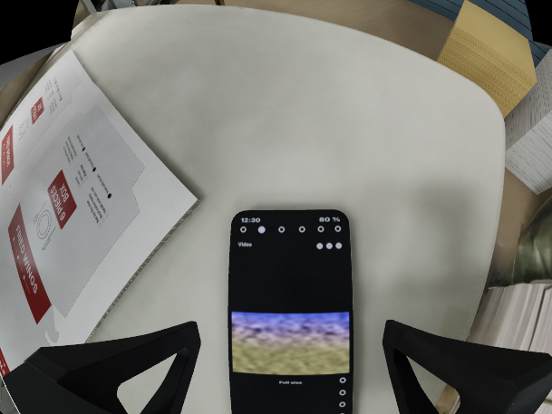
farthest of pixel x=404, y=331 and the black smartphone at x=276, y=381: black smartphone at x=276, y=381
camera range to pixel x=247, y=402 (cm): 12.6
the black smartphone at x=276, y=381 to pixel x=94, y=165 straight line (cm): 24.0
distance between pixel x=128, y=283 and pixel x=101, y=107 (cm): 20.4
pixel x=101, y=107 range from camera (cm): 22.9
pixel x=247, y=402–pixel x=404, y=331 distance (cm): 11.4
